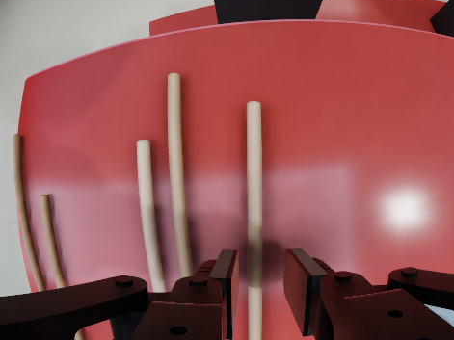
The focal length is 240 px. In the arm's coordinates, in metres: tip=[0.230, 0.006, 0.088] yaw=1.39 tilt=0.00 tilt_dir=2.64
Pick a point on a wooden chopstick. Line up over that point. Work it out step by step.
Wooden chopstick: at (255, 310)
Where the gripper would land: (261, 268)
Gap right in the image ~ -0.002 m
Gap up in the image ~ -0.022 m
Image right, in the arm's axes = (cos(yaw), sin(yaw)) = (cos(1.39), sin(1.39)) = (0.180, 0.984)
Image up, in the arm's axes = (-sin(yaw), cos(yaw)) = (-0.984, 0.180)
Move = gap right * image right + gap up * image up = -0.002 * (0.180, 0.984) + (-0.022) * (-0.984, 0.180) = (0.021, -0.006) m
Goal = tip + move = (0.230, 0.006) + (0.021, -0.006) = (0.251, 0.000) m
Length of the move = sqrt(0.021**2 + (-0.006)**2) = 0.022 m
Lined up before moving (within 0.02 m)? 0.022 >= 0.02, so no
